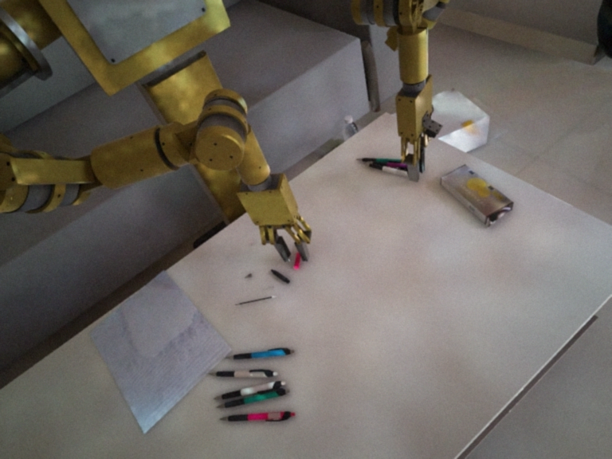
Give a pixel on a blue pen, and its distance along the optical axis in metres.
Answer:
(276,351), 0.744 metres

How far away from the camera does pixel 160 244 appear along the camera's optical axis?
4.415ft

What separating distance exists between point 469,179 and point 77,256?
1119mm

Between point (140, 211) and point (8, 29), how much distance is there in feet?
2.095

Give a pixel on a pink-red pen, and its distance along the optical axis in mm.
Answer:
(273, 414), 674 mm

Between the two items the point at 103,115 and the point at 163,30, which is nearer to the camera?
the point at 163,30

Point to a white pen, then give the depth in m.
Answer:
[249,374], 0.729 m

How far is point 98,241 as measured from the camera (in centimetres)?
120.2

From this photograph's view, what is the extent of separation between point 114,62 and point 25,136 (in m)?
1.034

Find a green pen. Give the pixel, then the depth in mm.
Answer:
(283, 392), 694 mm

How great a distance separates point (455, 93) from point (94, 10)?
4.177 ft

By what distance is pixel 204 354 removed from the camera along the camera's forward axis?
0.787m

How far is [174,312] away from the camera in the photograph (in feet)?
2.840

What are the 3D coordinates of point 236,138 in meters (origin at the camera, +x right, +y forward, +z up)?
(-0.088, 0.497, 0.116)

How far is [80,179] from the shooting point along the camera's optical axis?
550 mm

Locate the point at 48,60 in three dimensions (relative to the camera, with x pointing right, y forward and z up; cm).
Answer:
(-101.2, 154.2, 66.5)

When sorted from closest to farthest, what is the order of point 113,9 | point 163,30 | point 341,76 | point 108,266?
point 113,9 < point 163,30 < point 108,266 < point 341,76

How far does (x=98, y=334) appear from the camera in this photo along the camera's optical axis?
0.880m

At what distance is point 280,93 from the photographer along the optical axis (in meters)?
1.297

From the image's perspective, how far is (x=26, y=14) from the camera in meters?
0.689

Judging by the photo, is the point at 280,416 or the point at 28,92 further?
the point at 28,92
